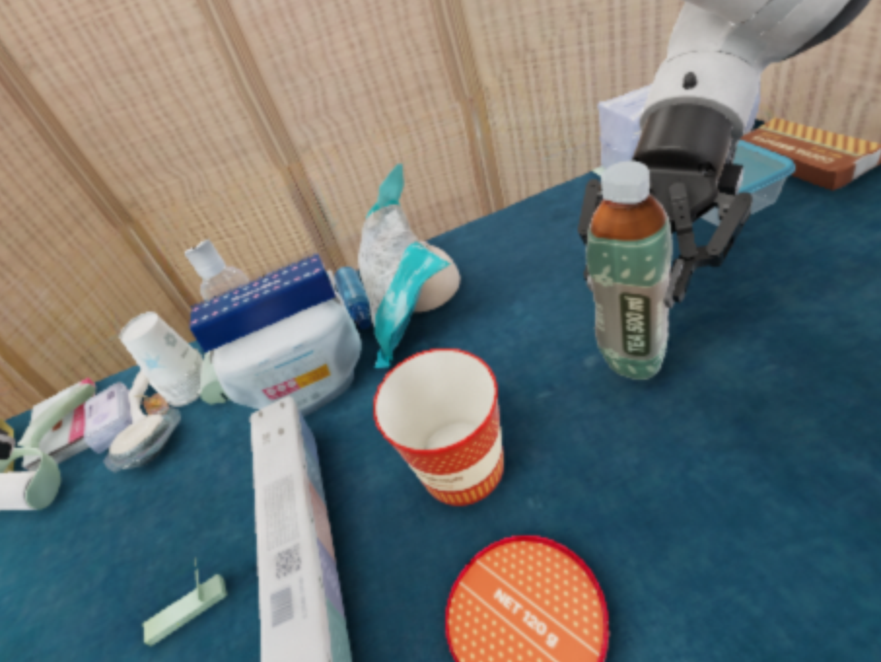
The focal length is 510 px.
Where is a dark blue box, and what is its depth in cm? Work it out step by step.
Position in the image: (224, 314)
Edge pixels: (192, 331), (328, 273)
Span in the image = sqrt((328 - 192)**2 + (331 - 273)**2) = 148 px
Real span ~ 15.8 cm
Depth = focal length * real span / span in the image = 510 * 15.8 / 148 = 54.4 cm
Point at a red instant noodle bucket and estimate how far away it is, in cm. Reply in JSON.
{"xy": [465, 446], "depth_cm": 40.5}
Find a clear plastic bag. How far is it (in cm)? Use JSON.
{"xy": [387, 254], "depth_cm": 63.2}
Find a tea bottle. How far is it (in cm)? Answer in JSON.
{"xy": [621, 312], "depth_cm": 43.4}
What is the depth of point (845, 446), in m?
0.420
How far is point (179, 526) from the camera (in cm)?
55.5
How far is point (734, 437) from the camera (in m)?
0.452
